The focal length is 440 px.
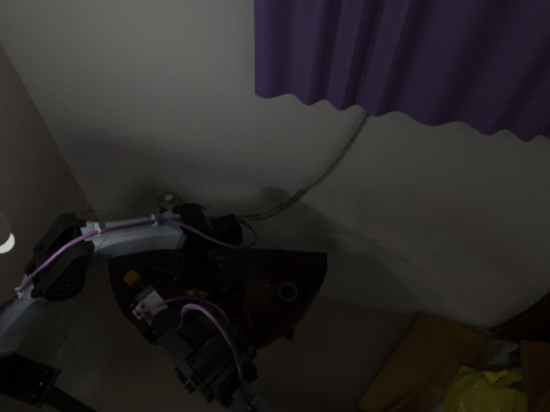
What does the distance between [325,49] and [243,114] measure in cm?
27.9

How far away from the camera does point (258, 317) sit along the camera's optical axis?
102.2cm

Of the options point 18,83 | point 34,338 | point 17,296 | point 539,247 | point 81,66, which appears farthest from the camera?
point 34,338

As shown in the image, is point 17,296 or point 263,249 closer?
point 17,296

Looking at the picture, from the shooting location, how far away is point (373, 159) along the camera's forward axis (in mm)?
1019

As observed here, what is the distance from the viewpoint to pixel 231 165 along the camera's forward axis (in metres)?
1.151

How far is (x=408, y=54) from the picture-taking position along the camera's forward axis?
75.1 cm

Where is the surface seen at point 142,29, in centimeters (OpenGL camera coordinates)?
(-26.1, 34.9, -85.8)

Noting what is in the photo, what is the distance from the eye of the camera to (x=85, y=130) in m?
1.163

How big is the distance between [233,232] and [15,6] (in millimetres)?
641

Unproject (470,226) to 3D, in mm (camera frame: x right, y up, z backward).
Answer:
(498, -51, -1144)

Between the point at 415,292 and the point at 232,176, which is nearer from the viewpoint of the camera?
the point at 232,176

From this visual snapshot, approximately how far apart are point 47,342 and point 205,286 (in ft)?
2.737

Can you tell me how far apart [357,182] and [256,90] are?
14.79 inches

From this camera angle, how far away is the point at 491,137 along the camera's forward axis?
897mm

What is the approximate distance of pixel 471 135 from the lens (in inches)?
35.57

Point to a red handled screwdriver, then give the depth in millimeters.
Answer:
(250, 328), 992 millimeters

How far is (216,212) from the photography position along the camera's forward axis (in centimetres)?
136.2
